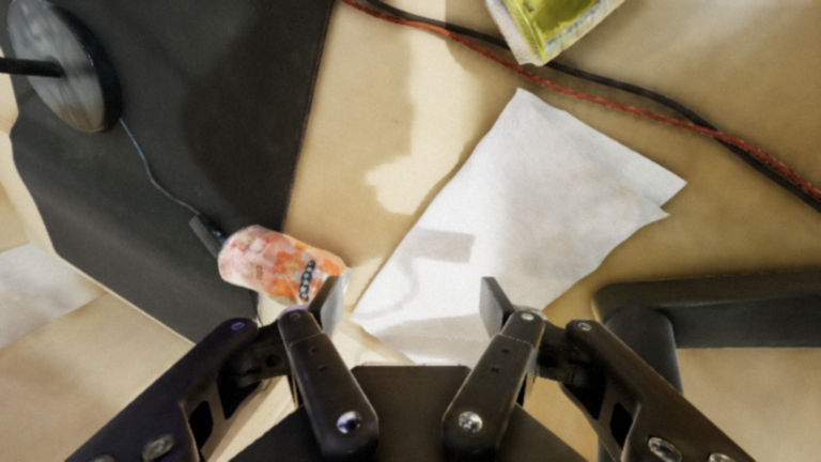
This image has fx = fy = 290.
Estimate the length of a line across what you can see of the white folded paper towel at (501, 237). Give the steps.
Physical span ≈ 12.9 cm
Opposite edges: (440, 191), (568, 288)
Span in pixels = √((568 − 440)² + (288 − 191)²) = 161 px
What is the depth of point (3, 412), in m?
0.364
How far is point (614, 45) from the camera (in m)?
0.171
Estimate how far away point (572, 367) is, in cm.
10.1
